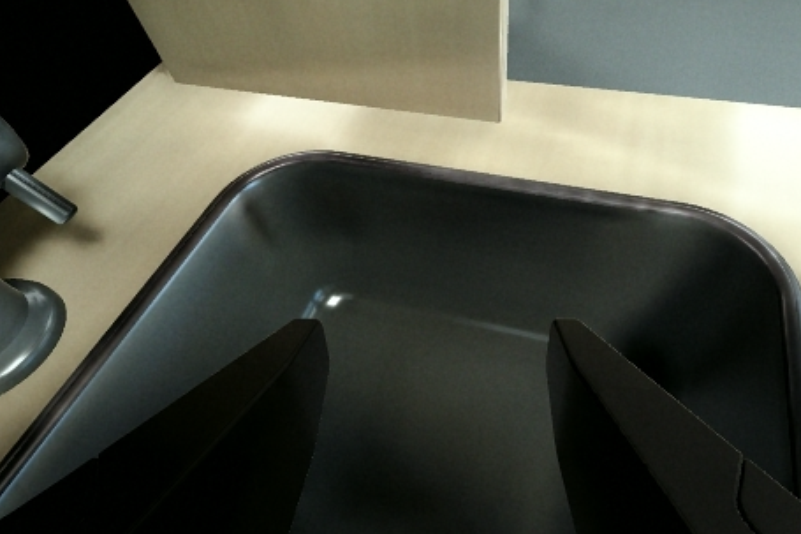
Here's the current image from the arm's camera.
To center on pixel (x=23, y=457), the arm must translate left.
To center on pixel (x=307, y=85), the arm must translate left.
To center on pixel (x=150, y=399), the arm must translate left.
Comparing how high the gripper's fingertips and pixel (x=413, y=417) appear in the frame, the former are higher.
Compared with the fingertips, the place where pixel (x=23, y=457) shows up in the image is lower.
